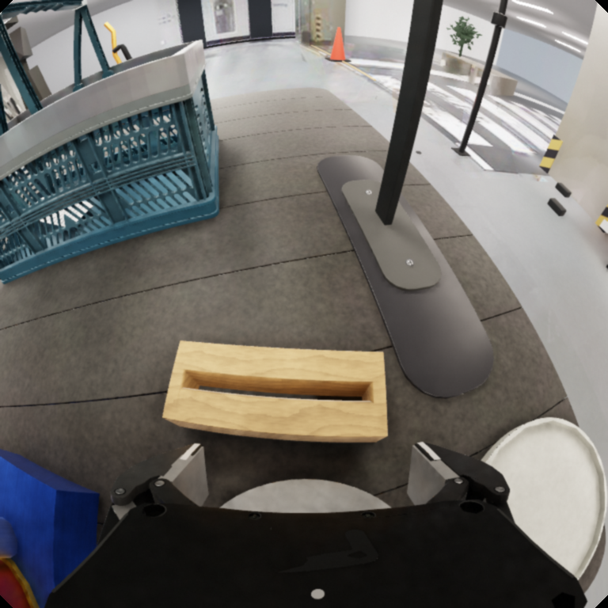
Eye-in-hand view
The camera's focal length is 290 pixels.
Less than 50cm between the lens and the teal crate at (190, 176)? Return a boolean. True
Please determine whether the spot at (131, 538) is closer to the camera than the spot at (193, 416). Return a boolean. True
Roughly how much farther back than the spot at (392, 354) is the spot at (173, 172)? 3.0cm
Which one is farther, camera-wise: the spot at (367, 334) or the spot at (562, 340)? The spot at (562, 340)
